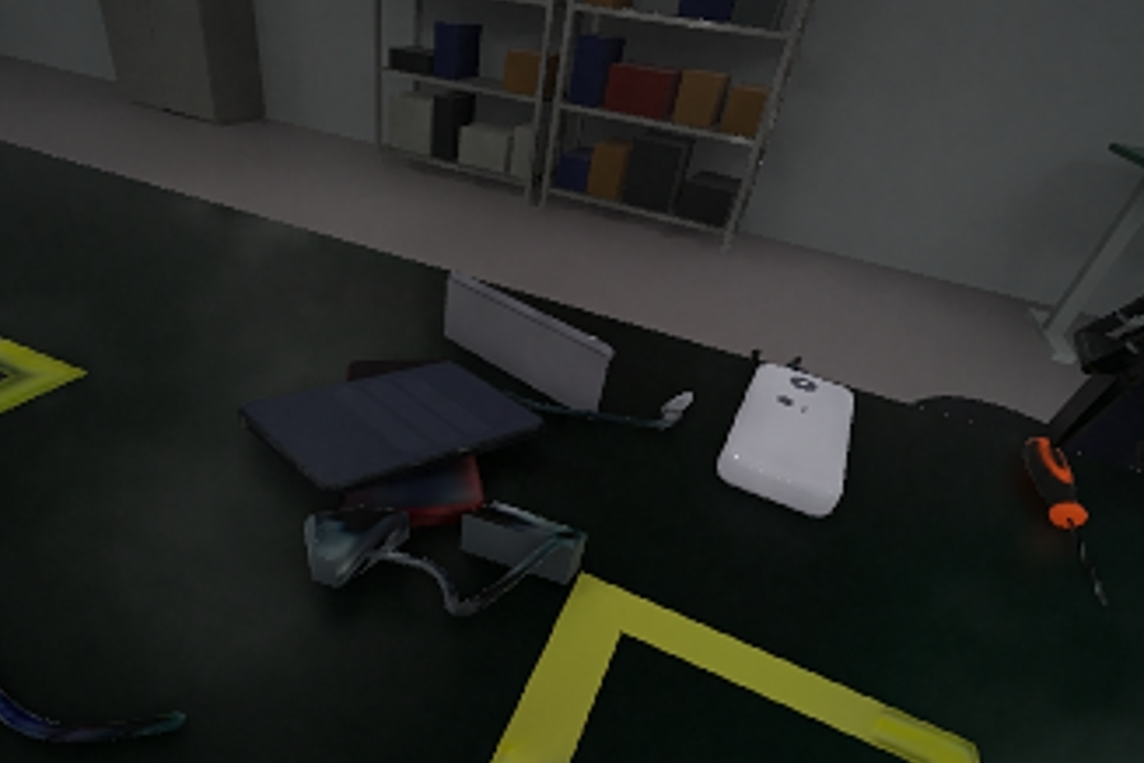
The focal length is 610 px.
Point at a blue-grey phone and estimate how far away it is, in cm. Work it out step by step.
Pixel: (418, 432)
Opposite edges: (272, 453), (517, 402)
Span in pixels = sqrt((517 - 272)^2 + (453 - 402)^2) = 250 px
Real span ≈ 16.1 cm
Depth = focal length * real span / span in pixels = 610 * 16.1 / 250 = 39.3 cm
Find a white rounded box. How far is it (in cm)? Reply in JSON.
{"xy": [799, 456], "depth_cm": 40.3}
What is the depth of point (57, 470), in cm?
35.9
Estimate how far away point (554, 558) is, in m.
0.318
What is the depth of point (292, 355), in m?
0.489
